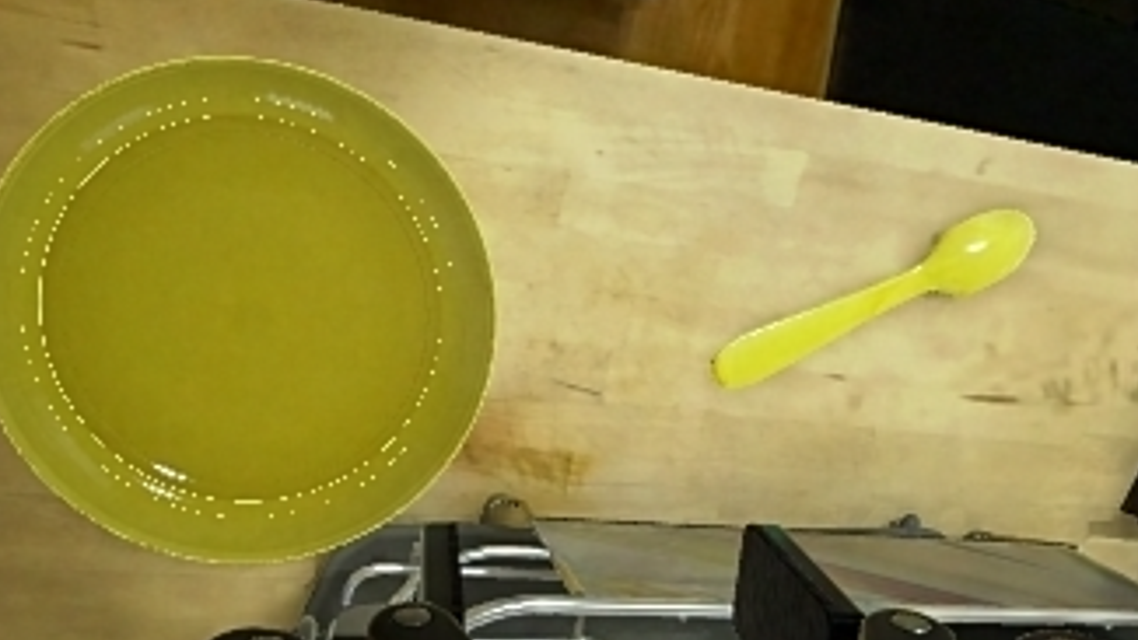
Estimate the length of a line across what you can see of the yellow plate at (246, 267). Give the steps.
Real size ≈ 18.7 cm
Opposite edges: (232, 55), (232, 563)
Apparent size = 563 - 55 = 508 px
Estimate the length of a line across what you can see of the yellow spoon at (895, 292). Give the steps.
Real size ≈ 15.8 cm
Opposite edges: (717, 382), (1032, 225)
Apparent size = √((1032 - 717)² + (382 - 225)²) = 352 px
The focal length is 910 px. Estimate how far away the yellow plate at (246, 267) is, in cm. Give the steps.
Distance = focal length × real size / apparent size = 910 × 18.7 / 508 = 33.5 cm
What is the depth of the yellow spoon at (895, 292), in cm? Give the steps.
Distance = focal length × real size / apparent size = 910 × 15.8 / 352 = 40.8 cm
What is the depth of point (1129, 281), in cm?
44.2
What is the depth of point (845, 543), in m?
0.369
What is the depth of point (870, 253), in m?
0.405
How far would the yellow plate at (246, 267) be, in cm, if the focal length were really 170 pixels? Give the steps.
Distance = focal length × real size / apparent size = 170 × 18.7 / 508 = 6.3 cm
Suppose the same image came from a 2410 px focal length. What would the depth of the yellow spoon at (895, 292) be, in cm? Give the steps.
Distance = focal length × real size / apparent size = 2410 × 15.8 / 352 = 108.2 cm
